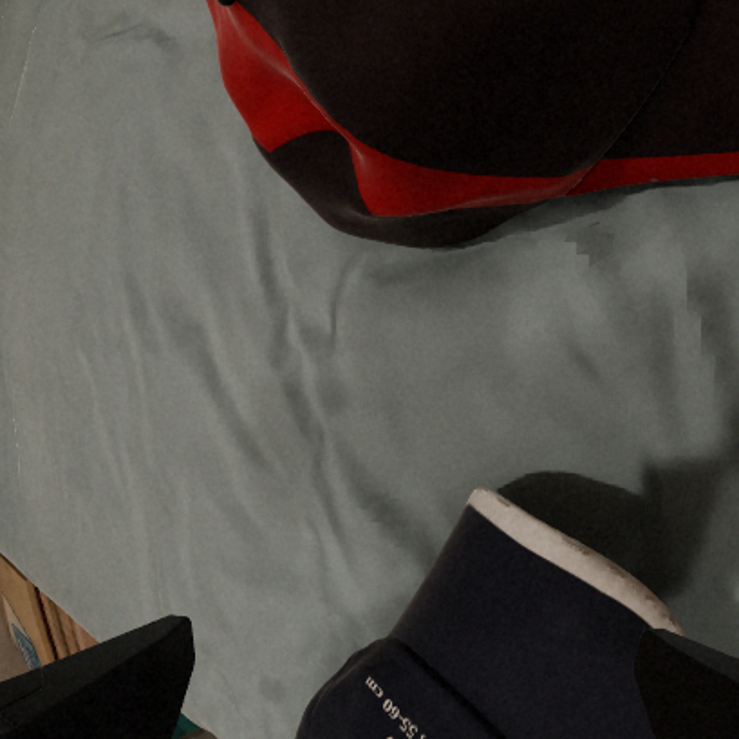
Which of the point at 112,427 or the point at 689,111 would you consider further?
the point at 112,427

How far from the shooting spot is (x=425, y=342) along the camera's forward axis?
0.851ft

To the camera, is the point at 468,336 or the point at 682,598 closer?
the point at 682,598

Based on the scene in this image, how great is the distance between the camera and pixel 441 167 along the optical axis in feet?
0.53

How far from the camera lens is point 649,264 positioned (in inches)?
7.37

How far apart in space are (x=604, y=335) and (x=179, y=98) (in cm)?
36.1

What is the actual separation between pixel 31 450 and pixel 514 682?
2.277 ft

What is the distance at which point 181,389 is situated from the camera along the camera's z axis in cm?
42.0

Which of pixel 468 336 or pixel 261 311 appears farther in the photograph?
pixel 261 311

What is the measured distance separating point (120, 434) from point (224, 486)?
0.16 metres

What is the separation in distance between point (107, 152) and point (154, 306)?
0.574 feet

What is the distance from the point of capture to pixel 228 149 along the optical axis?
370mm

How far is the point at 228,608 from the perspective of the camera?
1.307 ft

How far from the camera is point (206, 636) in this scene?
0.43 m

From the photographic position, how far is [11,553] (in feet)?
2.75

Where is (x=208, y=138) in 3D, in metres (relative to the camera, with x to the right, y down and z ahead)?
(-0.113, -0.167, 0.385)

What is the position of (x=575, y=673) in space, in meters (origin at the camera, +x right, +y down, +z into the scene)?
(0.065, 0.094, 0.158)
